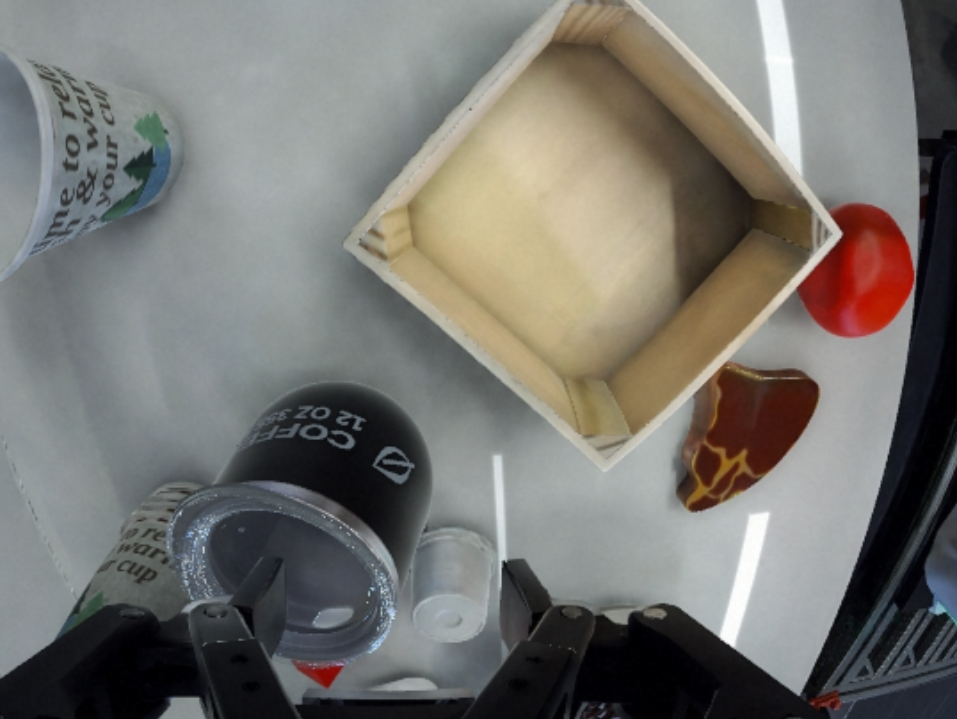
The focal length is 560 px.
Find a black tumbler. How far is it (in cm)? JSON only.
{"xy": [361, 463], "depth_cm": 19.4}
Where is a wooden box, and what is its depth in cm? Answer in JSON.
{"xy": [632, 198], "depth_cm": 22.3}
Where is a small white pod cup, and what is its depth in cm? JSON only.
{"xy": [449, 563], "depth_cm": 27.1}
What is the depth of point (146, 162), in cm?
21.2
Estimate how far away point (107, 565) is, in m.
0.25
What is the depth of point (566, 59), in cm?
20.7
